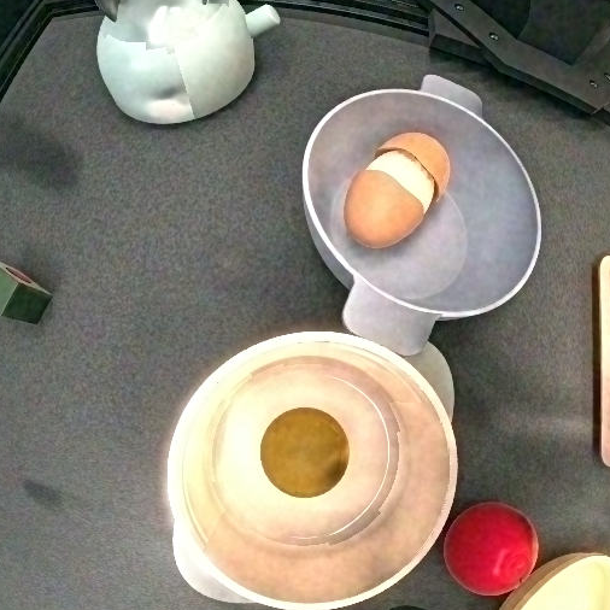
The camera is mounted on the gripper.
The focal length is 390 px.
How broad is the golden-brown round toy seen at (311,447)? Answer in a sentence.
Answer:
It's about 3.9 centimeters across.
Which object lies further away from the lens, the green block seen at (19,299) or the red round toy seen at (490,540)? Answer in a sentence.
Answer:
The green block is farther.
